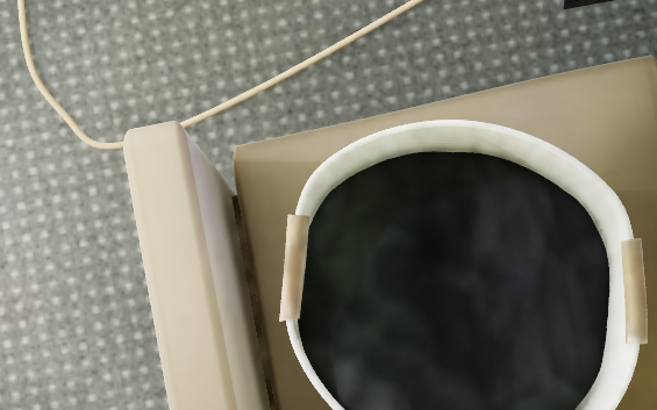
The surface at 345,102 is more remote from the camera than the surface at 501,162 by 0.72 m.
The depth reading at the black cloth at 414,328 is 2.33 m.
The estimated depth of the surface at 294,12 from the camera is 3.18 m.
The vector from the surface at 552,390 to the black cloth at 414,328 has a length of 0.19 m.
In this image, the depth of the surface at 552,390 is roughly 2.39 m.
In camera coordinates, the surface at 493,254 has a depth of 2.38 m.
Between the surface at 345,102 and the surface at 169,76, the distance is 0.28 m.
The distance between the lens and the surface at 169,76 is 3.18 m.
